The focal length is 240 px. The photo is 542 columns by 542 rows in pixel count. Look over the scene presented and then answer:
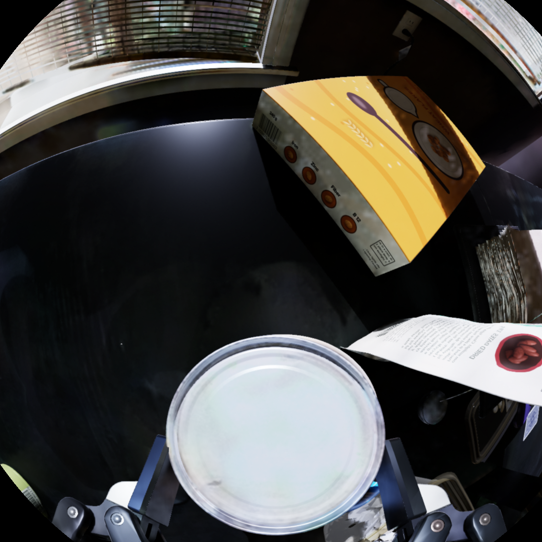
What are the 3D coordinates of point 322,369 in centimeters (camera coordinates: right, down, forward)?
(2.0, 4.0, 9.0)

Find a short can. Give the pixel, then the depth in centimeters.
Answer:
(304, 402), 8.3 centimeters

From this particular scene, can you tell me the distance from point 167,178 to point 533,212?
0.84m

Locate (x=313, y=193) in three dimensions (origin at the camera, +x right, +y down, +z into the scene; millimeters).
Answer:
(38, -71, 207)

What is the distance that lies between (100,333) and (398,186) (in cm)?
26.9

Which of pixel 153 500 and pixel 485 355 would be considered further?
pixel 485 355

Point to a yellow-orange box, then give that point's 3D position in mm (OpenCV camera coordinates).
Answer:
[368, 125], at (91, -139, 184)

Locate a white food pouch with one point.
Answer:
[519, 373]

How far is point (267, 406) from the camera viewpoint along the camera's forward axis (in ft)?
0.27

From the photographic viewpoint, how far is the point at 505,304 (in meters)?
0.16

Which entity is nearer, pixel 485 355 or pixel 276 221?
pixel 485 355

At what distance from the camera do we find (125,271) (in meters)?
0.17

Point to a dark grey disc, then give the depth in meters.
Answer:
(432, 413), 0.154 meters

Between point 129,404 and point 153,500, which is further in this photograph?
point 129,404

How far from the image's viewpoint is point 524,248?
0.16m

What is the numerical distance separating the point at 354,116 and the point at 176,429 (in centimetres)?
26.5

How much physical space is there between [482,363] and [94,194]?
0.992ft

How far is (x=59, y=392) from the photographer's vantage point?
12.8cm

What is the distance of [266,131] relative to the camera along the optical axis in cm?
20.7

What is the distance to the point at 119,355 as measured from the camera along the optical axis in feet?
0.49

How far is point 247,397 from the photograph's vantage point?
8.5cm
